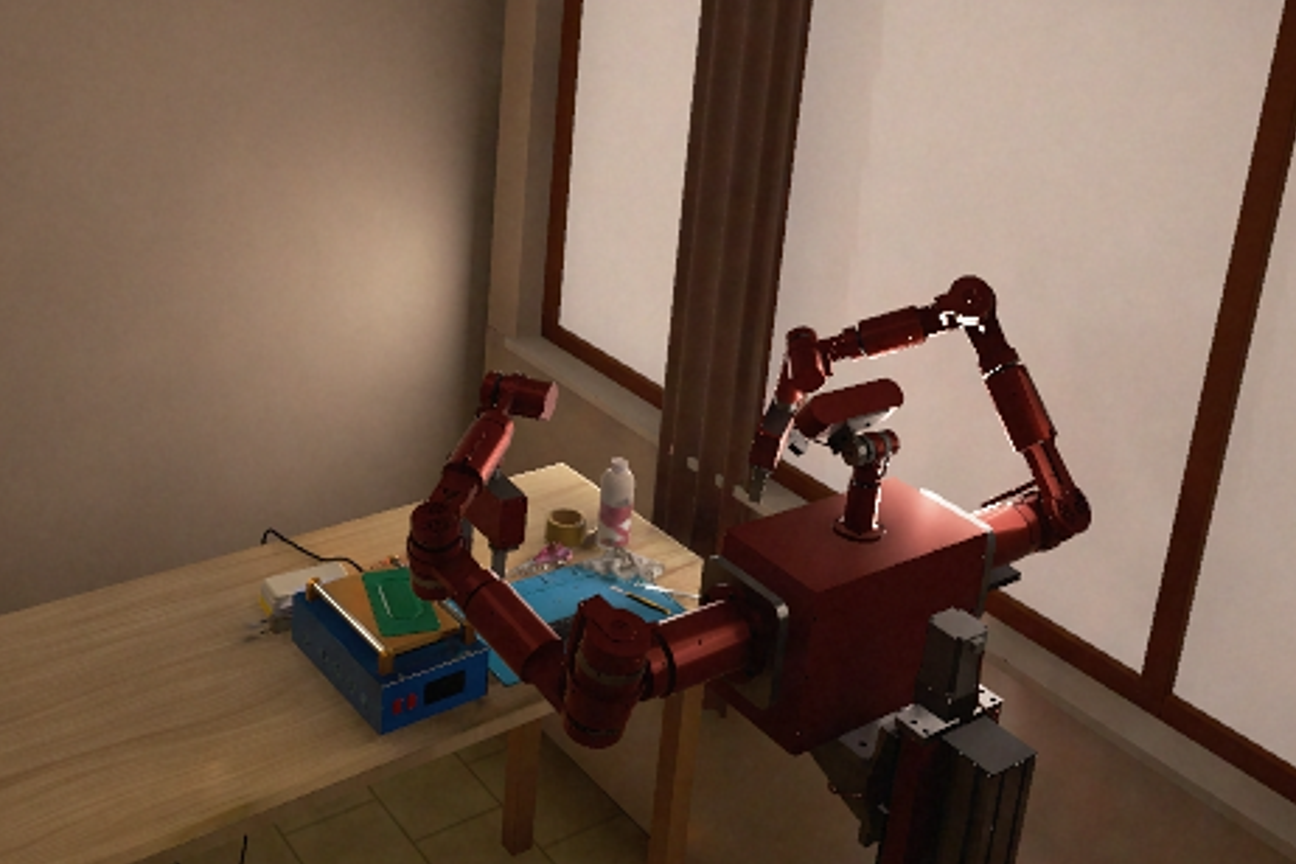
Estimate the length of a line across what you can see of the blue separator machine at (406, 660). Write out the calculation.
Real span ≈ 26.2 cm
Edges: (333, 580), (451, 709)
Span in pixels = √((451 - 333)² + (709 - 580)²) = 175 px
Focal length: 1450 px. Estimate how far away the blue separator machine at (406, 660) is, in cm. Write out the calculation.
Depth = focal length × real span / span in pixels = 1450 × 26.2 / 175 = 217.1 cm
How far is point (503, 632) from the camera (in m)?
1.708
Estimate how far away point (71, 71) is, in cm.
260.8
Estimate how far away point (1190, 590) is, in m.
2.043
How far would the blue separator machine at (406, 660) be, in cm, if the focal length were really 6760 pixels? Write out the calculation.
Depth = focal length × real span / span in pixels = 6760 × 26.2 / 175 = 1012.1 cm
